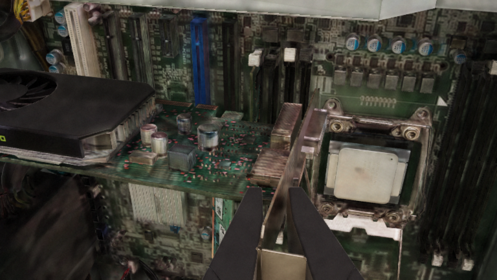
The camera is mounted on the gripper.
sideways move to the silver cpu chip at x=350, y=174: Right 6 centimeters
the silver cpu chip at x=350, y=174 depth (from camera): 31 centimeters
